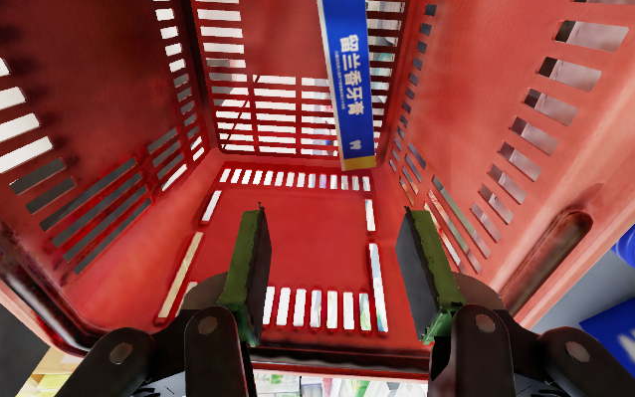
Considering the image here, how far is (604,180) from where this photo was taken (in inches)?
4.60

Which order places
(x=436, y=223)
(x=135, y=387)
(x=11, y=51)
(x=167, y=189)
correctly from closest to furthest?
(x=135, y=387), (x=11, y=51), (x=167, y=189), (x=436, y=223)

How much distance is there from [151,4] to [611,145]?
0.320 meters

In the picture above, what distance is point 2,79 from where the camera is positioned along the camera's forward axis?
14.2 centimetres

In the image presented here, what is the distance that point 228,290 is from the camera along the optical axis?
0.250 ft

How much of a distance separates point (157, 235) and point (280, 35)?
0.240m

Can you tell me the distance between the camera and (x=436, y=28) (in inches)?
9.07

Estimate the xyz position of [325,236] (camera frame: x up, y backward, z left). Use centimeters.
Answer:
(-4.0, -29.2, -0.9)

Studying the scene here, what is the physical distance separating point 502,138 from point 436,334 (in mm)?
124

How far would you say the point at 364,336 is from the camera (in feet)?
0.726

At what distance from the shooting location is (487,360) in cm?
6.1

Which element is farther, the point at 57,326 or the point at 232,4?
the point at 232,4

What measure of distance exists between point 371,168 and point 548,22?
0.255 meters

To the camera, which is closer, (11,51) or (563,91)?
(563,91)

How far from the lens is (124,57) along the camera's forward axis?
214 mm

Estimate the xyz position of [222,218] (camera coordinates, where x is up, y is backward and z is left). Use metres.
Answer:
(-0.022, -0.304, 0.105)

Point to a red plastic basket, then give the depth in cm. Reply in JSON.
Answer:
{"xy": [97, 100], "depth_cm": 19.5}

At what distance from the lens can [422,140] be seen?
25.6 cm

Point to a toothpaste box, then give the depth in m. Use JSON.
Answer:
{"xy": [350, 99], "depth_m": 0.277}
